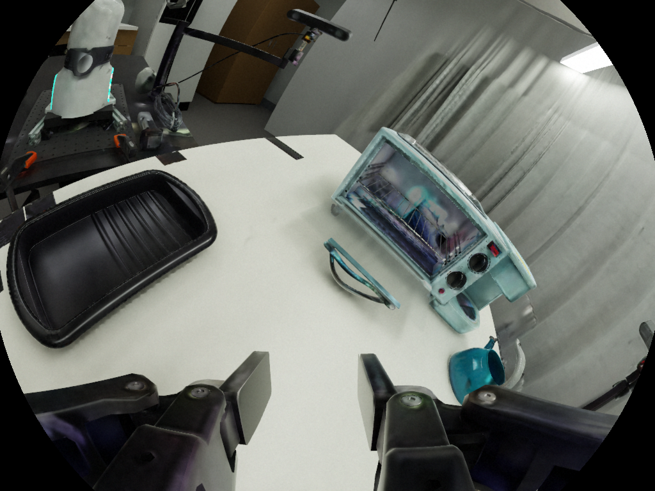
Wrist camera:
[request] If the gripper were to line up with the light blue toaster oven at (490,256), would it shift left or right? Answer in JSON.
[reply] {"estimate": "right"}
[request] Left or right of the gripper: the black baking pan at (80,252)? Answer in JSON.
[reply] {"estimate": "left"}
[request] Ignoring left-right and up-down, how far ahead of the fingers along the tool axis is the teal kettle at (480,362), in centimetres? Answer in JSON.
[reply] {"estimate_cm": 23.0}
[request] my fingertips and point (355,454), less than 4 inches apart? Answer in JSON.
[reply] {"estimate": false}
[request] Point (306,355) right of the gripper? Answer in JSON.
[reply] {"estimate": false}
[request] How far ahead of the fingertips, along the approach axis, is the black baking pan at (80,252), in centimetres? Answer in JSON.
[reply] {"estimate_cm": 5.2}
